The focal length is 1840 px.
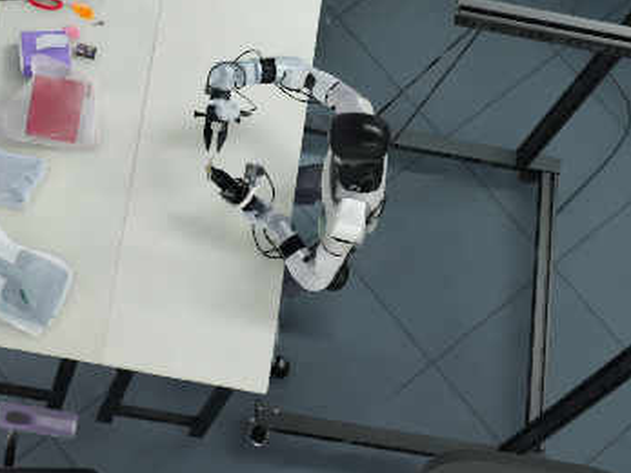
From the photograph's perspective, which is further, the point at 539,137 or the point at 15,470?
the point at 539,137

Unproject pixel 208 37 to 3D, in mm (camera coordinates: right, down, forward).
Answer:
(-272, -506, 4659)

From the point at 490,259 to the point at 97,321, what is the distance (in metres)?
1.535

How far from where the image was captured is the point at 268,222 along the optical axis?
4399 mm

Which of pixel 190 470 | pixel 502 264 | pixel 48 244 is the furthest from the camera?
pixel 502 264

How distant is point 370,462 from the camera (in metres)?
5.171

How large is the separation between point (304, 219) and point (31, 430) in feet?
4.373

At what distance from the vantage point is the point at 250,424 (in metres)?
5.133

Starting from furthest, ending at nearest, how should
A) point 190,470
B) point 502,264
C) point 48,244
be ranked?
point 502,264 > point 190,470 > point 48,244

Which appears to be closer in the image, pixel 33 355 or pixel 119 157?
pixel 119 157

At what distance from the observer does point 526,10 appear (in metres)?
3.647

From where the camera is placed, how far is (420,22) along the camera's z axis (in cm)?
569.4

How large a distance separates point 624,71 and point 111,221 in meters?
2.050

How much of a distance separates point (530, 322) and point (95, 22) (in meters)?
1.641

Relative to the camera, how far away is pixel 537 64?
5.732m

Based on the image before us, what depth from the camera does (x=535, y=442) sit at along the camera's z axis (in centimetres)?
488.7

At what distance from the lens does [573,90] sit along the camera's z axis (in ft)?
16.380

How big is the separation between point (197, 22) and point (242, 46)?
0.428 ft

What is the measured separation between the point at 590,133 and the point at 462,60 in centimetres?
45.1

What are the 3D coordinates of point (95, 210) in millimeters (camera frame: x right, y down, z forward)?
(-532, -64, 4433)

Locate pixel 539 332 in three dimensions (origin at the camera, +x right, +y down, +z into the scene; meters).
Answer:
(0.637, 0.272, 5.275)

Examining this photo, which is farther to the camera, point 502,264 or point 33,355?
point 502,264

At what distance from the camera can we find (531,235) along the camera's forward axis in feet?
18.124
